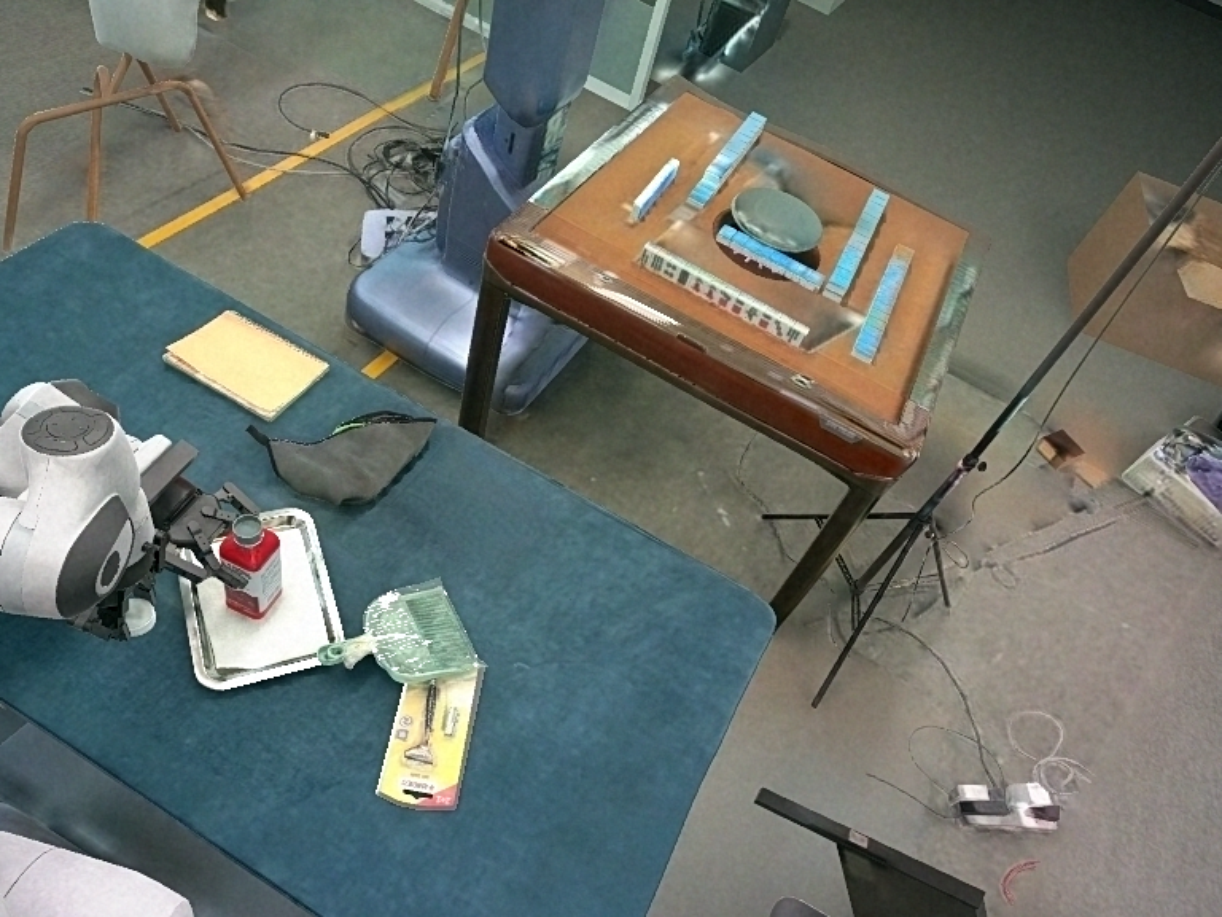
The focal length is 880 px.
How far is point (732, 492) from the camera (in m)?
2.573
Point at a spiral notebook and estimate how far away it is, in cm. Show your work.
Pixel: (280, 371)
Edge pixels: (193, 332), (301, 394)
Apparent size = sqrt((301 - 193)**2 + (394 - 332)**2) = 125 px
True size ~ 21.3 cm
Distance = focal length * true size / apparent size = 880 * 21.3 / 125 = 150.0 cm
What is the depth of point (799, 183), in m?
2.287
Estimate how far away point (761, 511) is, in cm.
255.4
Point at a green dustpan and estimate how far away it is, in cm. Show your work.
Pixel: (428, 618)
Edge pixels: (318, 662), (461, 622)
Apparent size = sqrt((461 - 318)**2 + (662 - 622)**2) = 148 px
True size ~ 20.7 cm
Distance = focal length * true size / apparent size = 880 * 20.7 / 148 = 123.1 cm
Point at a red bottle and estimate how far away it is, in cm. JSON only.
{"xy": [245, 559], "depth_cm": 110.3}
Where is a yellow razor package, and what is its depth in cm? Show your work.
Pixel: (441, 736)
Edge pixels: (393, 726), (469, 742)
Apparent size = sqrt((469 - 393)**2 + (742 - 726)**2) = 78 px
True size ~ 10.2 cm
Distance = focal length * true size / apparent size = 880 * 10.2 / 78 = 115.1 cm
